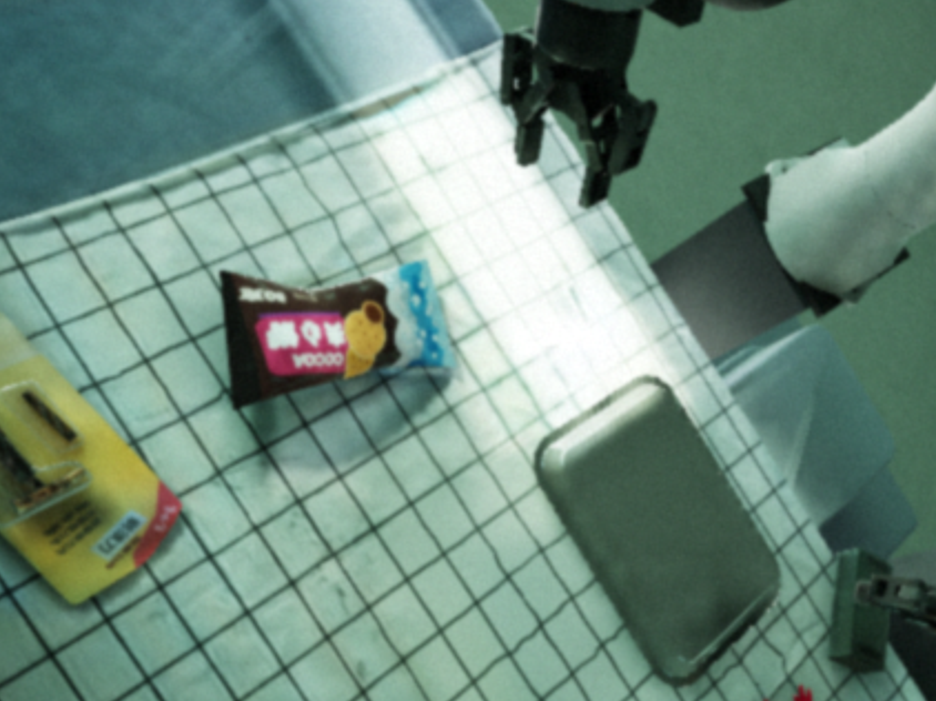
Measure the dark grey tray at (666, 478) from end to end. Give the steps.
True span ~ 25.5 cm
Edges: (588, 408), (733, 645)
Span in the image = sqrt((733 - 588)**2 + (645 - 408)**2) = 278 px
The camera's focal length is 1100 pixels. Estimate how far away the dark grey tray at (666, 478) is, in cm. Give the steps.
Distance from the camera = focal length * true span / span in the image = 1100 * 25.5 / 278 = 100.9 cm
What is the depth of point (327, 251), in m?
0.896
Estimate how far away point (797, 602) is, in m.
1.071
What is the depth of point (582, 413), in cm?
99.1
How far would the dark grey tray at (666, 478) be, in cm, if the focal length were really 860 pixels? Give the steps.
Distance from the camera = focal length * true span / span in the image = 860 * 25.5 / 278 = 78.9 cm
